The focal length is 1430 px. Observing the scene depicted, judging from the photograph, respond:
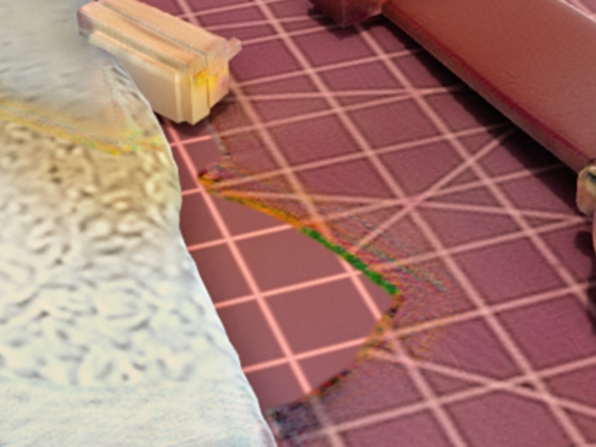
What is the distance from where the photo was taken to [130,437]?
0.121 meters

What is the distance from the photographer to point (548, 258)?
14.7 centimetres

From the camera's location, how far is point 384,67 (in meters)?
0.179

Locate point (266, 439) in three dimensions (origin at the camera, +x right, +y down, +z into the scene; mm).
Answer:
(-3, 18, 121)

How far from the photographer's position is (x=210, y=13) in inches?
7.55

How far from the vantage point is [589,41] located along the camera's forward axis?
17.3 centimetres

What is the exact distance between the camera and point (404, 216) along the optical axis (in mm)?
154

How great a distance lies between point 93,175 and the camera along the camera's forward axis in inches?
5.94

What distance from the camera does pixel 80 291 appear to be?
0.447 feet

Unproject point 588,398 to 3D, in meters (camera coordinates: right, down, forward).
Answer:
(0.026, 0.016, 0.131)

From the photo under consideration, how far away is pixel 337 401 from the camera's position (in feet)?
0.430

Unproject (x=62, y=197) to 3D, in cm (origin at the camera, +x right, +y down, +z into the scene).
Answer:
(-2.4, -0.3, 14.8)
